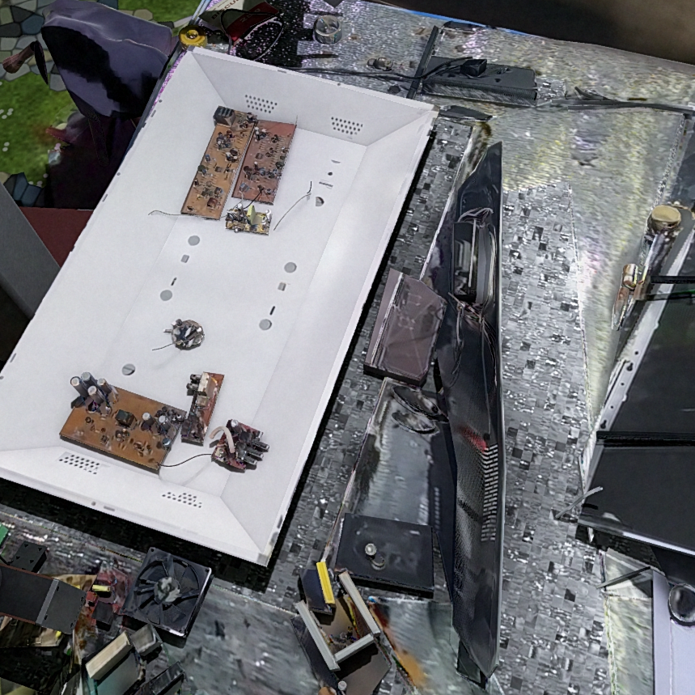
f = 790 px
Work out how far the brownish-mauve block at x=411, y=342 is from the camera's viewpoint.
Depth: 1063mm.
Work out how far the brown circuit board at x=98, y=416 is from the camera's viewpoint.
Depth: 1043mm.
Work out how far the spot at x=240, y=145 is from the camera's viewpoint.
Depth: 1232mm.
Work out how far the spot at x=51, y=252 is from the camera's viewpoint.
Depth: 1622mm.
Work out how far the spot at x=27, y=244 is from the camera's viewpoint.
Depth: 1301mm.
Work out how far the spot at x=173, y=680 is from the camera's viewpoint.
Depth: 894mm.
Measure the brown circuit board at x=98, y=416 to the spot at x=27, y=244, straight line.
Estimated: 414mm.
